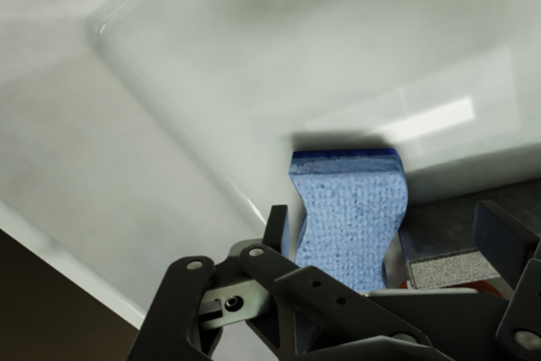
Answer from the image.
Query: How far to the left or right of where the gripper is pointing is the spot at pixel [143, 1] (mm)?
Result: 116 mm to the left
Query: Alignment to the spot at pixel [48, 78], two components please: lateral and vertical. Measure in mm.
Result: 150 mm to the left and 63 mm up
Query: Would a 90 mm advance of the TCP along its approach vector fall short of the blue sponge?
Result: no
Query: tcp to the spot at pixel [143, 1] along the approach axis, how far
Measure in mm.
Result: about 37 mm
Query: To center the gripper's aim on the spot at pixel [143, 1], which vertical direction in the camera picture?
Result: up
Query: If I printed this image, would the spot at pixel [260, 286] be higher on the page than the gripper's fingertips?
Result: no
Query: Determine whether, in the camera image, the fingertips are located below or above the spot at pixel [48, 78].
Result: below
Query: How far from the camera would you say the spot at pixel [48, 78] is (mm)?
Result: about 156 mm
